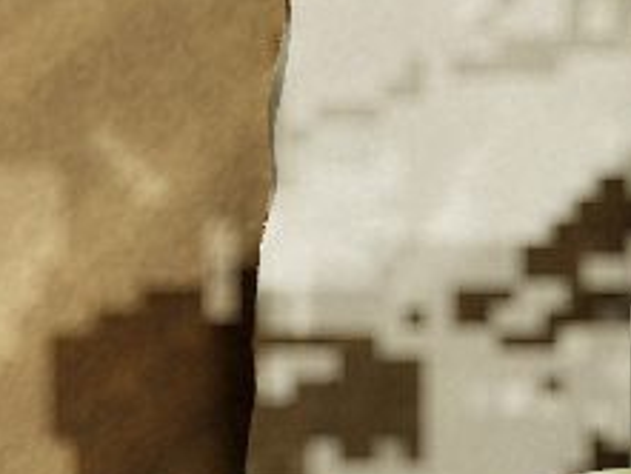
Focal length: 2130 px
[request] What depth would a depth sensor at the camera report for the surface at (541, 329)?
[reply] Roughly 19.5 centimetres
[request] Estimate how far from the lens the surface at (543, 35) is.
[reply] Roughly 17.4 centimetres
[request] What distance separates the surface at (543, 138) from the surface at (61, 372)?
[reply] Roughly 4.6 centimetres
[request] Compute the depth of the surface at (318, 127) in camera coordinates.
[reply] Roughly 17.9 centimetres
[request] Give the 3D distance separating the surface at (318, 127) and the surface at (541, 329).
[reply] Roughly 3.2 centimetres
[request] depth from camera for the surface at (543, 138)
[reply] Roughly 18.1 centimetres
